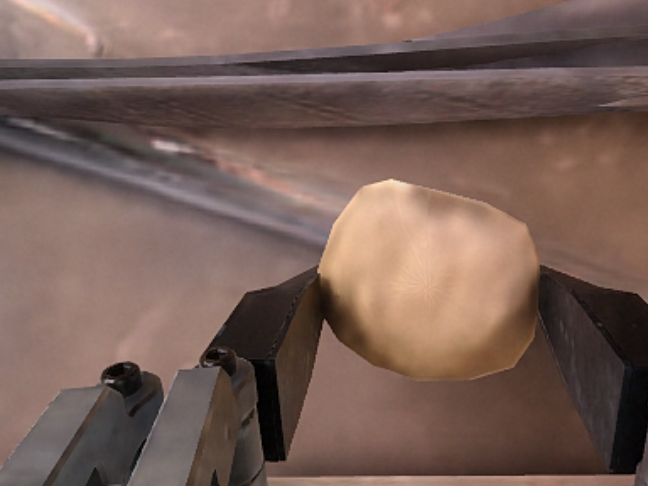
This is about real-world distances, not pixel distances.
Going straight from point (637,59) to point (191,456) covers 6.4in.
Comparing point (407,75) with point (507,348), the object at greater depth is point (407,75).
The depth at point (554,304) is 4.2in.
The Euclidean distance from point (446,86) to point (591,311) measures 3.5in.
